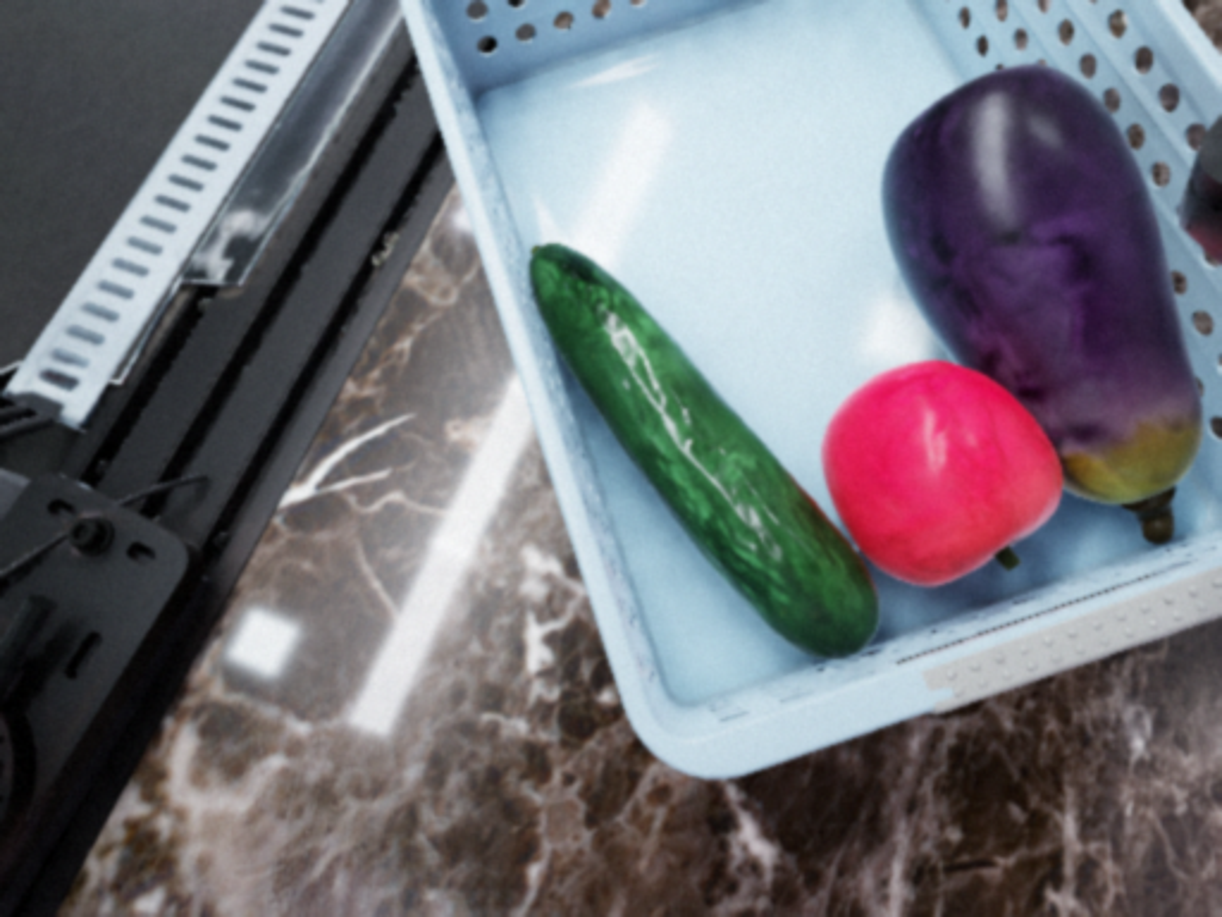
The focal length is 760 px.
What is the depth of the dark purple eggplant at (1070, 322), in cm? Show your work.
Real size: about 14.5 cm
Edges: (954, 90), (1174, 529)
Apparent size = sqrt((1174 - 954)^2 + (529 - 90)^2) = 491 px
Depth = focal length * real size / apparent size = 760 * 14.5 / 491 = 22.4 cm
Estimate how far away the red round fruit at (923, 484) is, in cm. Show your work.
Real size: about 5.9 cm
Edges: (849, 534), (1030, 414)
Apparent size = sqrt((1030 - 849)^2 + (534 - 414)^2) = 217 px
Depth = focal length * real size / apparent size = 760 * 5.9 / 217 = 20.7 cm
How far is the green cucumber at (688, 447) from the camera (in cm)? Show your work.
Real size: about 17.0 cm
Edges: (529, 263), (862, 649)
Apparent size = sqrt((862 - 529)^2 + (649 - 263)^2) = 510 px
Depth = focal length * real size / apparent size = 760 * 17.0 / 510 = 25.3 cm
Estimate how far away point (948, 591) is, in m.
0.251
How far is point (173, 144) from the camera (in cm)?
33.4
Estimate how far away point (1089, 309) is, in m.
0.213
